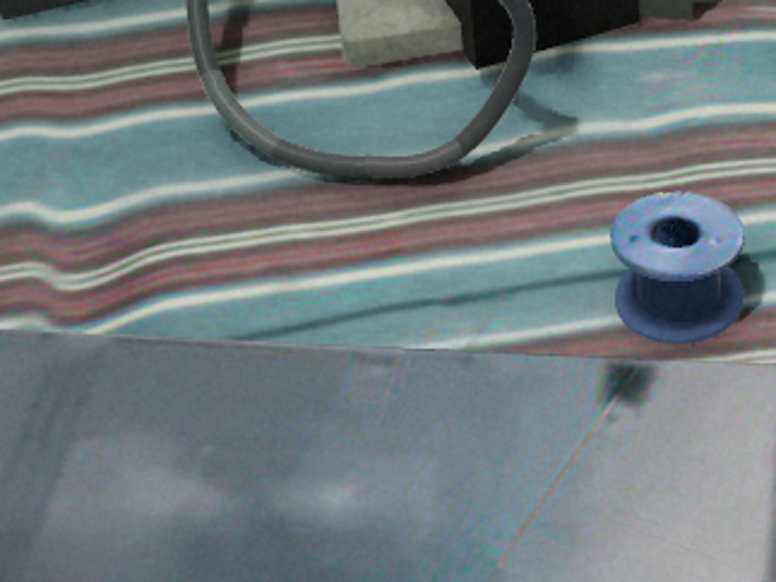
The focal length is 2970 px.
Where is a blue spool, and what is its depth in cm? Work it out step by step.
Position in the image: (659, 251)
Edges: (677, 192), (677, 343)
Size in the image = 343 - 192 = 151 px
Real size ≈ 3.5 cm
Distance = focal length × real size / size in the image = 2970 × 3.5 / 151 = 68.8 cm
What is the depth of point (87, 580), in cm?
57.5
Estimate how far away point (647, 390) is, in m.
0.615
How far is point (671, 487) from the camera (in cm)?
59.4
